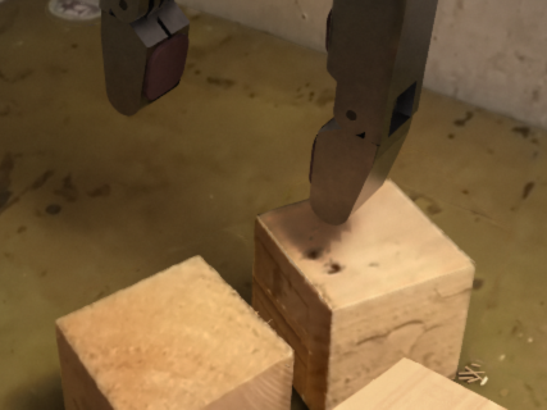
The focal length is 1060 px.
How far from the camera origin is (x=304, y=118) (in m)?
0.723

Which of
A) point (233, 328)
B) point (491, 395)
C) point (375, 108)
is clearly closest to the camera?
point (375, 108)

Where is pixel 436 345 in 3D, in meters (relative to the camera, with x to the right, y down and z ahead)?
(0.080, 0.069, 0.520)

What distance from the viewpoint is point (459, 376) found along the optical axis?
1.801 feet

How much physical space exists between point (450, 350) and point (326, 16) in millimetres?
322

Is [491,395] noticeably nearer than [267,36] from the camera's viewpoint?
Yes

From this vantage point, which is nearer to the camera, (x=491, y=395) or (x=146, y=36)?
(x=146, y=36)

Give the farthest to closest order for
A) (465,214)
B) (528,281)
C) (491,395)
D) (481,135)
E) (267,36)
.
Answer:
(267,36), (481,135), (465,214), (528,281), (491,395)

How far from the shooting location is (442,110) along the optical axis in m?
0.734

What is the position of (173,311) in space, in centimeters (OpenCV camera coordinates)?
(-4.5, 4.8, 47.0)

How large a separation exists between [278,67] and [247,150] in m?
0.104

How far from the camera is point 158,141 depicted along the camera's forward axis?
0.699 meters

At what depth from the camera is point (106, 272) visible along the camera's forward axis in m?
0.602

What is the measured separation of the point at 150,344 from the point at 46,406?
0.101 m

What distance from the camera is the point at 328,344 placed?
1.587ft

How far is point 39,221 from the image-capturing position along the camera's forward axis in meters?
0.634

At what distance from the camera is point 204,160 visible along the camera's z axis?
684 mm

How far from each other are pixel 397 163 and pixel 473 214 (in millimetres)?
65

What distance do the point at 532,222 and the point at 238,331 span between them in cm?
25.5

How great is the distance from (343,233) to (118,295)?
0.113 metres

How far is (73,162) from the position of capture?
2.230ft

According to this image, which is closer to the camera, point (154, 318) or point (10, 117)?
point (154, 318)

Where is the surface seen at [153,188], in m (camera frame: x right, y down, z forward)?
(-0.076, -0.010, 0.661)
